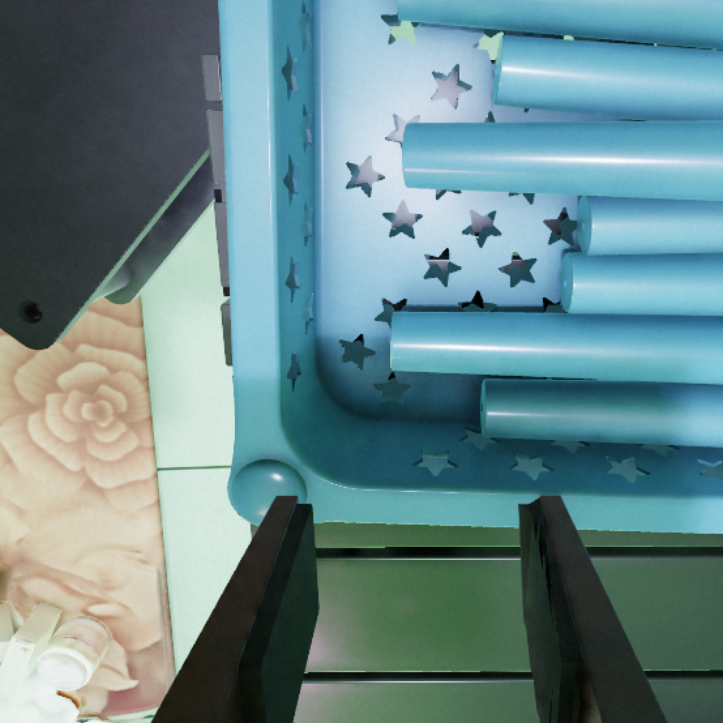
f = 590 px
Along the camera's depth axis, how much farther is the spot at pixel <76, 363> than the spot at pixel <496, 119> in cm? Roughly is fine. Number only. 60
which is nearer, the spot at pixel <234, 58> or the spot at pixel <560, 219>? spot at pixel <234, 58>
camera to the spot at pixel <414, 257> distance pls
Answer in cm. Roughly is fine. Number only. 18
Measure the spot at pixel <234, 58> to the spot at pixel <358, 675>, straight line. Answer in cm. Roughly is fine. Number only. 24
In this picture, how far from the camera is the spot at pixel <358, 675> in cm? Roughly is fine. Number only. 27
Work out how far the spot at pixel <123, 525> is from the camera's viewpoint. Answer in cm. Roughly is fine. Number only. 84
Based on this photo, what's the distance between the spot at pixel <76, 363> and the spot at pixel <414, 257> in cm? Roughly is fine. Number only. 68
